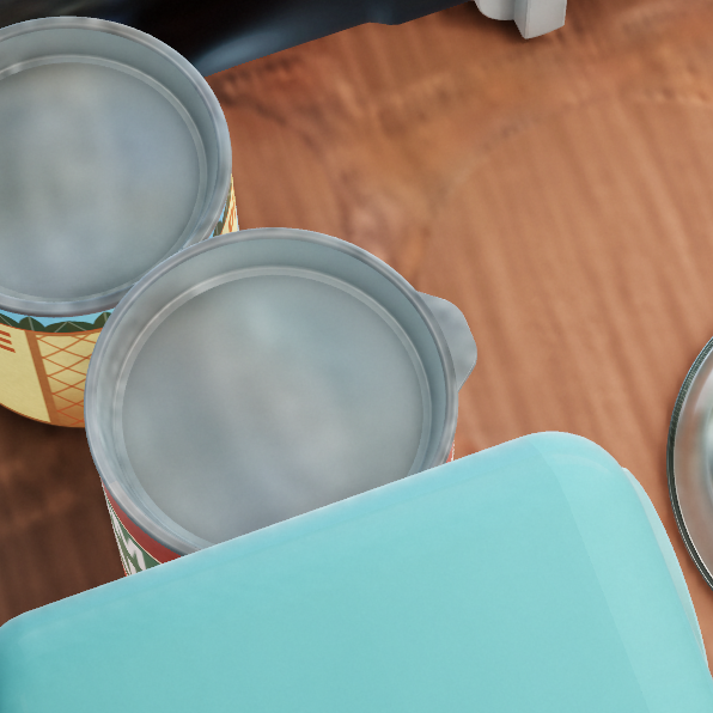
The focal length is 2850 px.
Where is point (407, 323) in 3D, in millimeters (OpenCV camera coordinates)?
(9, -6, 519)

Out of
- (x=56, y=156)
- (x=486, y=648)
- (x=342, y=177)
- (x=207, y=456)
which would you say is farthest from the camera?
(x=342, y=177)

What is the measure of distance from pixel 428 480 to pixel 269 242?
9.8 centimetres

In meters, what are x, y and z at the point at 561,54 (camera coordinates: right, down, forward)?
(0.046, -0.067, 0.635)

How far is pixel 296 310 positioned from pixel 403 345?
0.02 meters

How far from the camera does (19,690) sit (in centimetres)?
41.5

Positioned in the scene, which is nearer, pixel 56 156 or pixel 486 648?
pixel 486 648

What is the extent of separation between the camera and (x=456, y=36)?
63.7 centimetres

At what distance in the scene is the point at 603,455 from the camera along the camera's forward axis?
1.428ft

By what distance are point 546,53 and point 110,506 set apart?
0.17 metres

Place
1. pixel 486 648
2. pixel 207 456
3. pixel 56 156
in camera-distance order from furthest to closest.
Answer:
pixel 56 156
pixel 207 456
pixel 486 648

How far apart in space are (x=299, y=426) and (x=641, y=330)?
4.62 inches

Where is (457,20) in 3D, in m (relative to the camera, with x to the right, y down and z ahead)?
(0.023, -0.075, 0.639)

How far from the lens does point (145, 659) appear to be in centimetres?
41.5

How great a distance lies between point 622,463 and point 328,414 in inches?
3.91

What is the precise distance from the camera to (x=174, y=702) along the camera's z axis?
41.2 cm

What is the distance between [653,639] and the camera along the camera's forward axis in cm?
41.6

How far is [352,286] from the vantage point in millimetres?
525

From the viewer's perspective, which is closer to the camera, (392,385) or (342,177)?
(392,385)

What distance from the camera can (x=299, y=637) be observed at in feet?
1.37

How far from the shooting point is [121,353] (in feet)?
1.70

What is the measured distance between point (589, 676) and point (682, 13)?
0.854 feet
